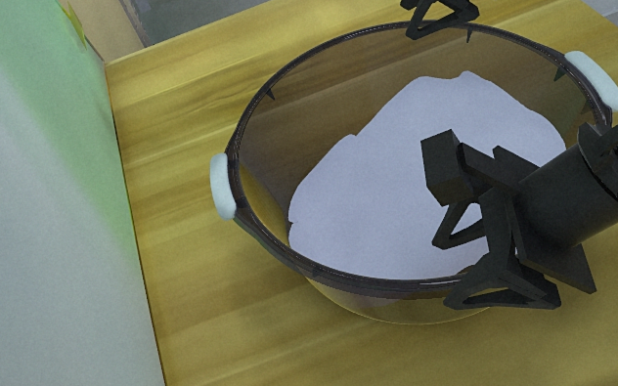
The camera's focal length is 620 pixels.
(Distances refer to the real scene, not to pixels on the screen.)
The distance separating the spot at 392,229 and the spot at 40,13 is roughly 60.6 cm.
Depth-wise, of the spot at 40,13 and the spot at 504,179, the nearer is the spot at 504,179.
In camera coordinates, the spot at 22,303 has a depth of 46.3 cm.
